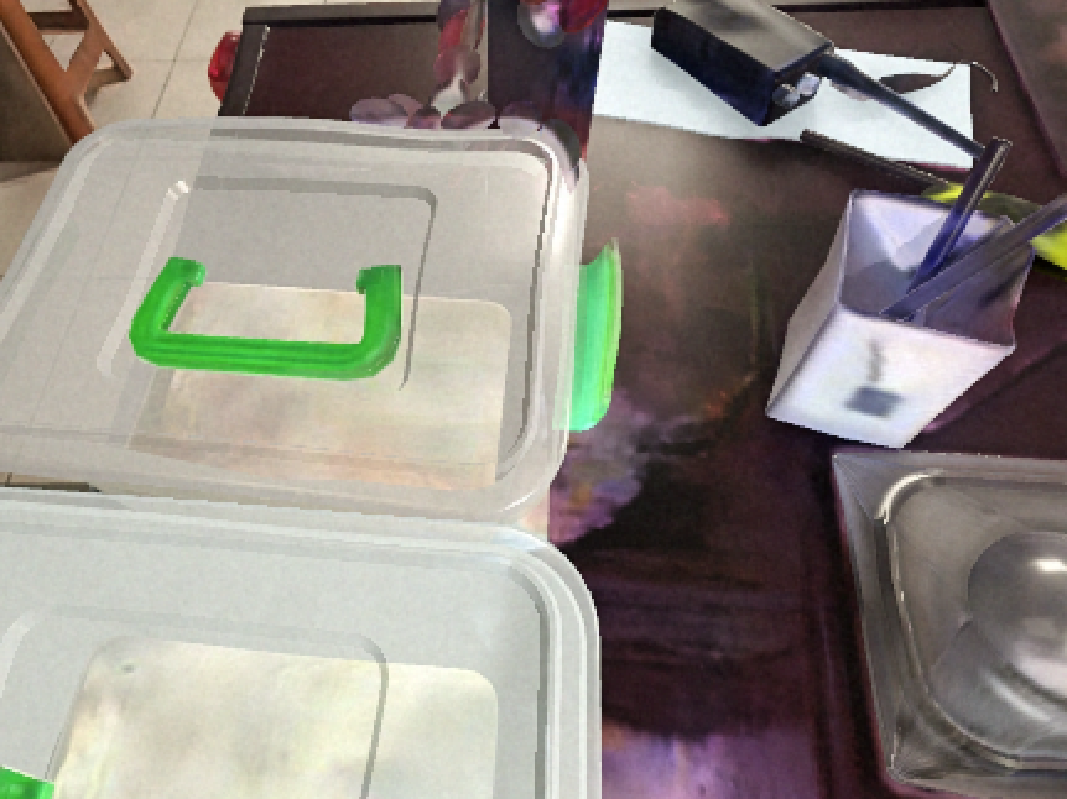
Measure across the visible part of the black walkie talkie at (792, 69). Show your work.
True size ≈ 19.9 cm
Endpoints: (653, 24), (935, 116)
Apparent size = √((935 - 653)² + (116 - 24)²) = 297 px
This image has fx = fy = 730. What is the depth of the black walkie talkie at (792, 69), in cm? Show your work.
Distance = focal length × true size / apparent size = 730 × 19.9 / 297 = 48.9 cm
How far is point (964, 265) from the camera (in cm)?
32.3
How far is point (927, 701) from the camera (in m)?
0.315
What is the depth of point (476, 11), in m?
0.378
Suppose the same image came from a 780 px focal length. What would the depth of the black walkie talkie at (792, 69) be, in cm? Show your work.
Distance = focal length × true size / apparent size = 780 × 19.9 / 297 = 52.3 cm
